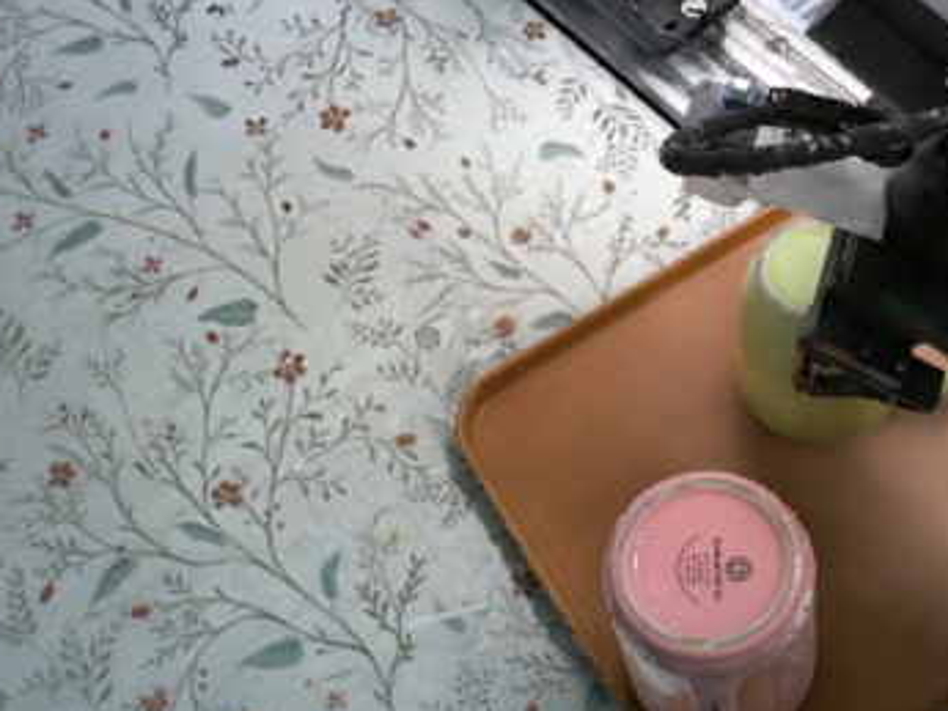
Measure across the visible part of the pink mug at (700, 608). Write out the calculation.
Physical size ≈ 8.4 cm
Endpoints: (607, 608), (812, 608)
Apparent size = 812 - 607 = 205 px
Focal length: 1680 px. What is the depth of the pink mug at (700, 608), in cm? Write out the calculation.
Distance = focal length · physical size / apparent size = 1680 · 8.4 / 205 = 68.8 cm
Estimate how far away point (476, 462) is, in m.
0.84
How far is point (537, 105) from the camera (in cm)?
99.0
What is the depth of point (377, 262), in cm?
93.6
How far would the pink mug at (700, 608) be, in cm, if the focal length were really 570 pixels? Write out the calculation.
Distance = focal length · physical size / apparent size = 570 · 8.4 / 205 = 23.4 cm
